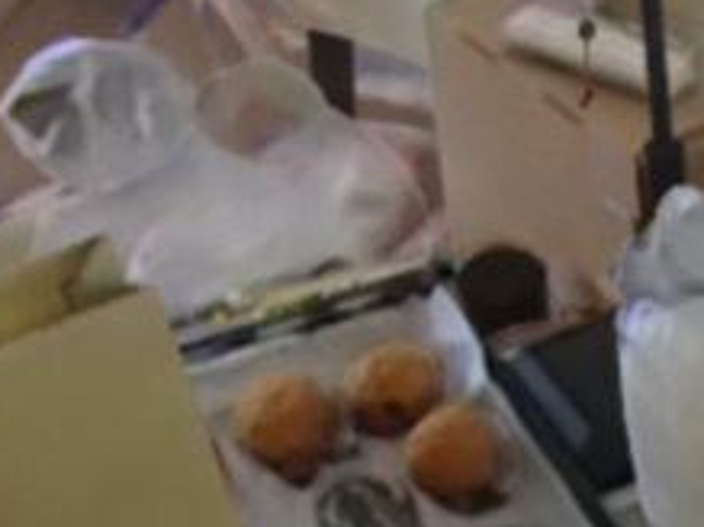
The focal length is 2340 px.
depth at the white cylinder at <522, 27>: 1.54 m
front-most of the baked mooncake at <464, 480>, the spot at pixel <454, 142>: The baked mooncake at <464, 480>
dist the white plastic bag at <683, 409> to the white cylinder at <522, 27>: 0.48 m
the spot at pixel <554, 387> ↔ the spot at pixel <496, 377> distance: 0.03 m
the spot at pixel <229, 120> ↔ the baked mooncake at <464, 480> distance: 0.44 m
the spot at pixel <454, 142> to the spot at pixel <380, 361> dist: 0.37 m
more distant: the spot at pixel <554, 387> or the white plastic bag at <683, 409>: The spot at pixel <554, 387>
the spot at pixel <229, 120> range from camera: 1.60 m
